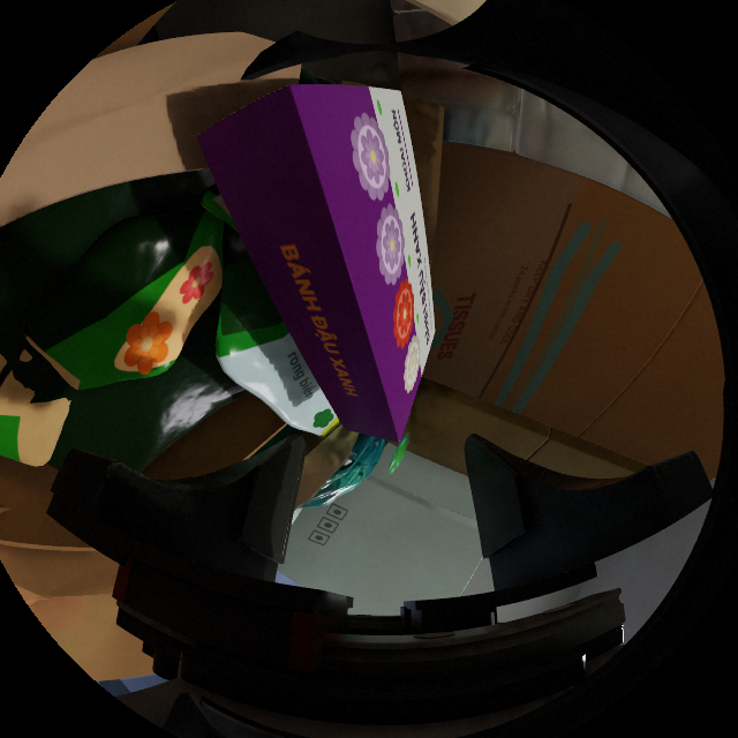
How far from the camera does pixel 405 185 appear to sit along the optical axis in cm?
15.8

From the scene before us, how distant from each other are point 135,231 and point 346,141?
0.421 feet

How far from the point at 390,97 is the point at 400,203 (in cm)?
7.3

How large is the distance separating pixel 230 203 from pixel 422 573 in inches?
34.77

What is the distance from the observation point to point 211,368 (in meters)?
0.232

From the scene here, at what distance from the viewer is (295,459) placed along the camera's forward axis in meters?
0.133

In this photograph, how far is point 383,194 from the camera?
0.130 m

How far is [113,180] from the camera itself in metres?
0.062

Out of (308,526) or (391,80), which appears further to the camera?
(308,526)

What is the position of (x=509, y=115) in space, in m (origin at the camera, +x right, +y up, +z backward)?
(0.145, 0.261, -0.187)

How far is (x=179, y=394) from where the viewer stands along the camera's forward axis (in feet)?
0.716

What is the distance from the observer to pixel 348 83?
0.136 meters

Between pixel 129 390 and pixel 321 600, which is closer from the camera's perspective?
pixel 321 600

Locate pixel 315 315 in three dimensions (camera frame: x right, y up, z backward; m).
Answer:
(-0.027, 0.027, -0.140)

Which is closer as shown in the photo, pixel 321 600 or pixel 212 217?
pixel 321 600

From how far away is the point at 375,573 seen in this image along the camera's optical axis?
68.5cm

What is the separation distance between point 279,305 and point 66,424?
21.6cm
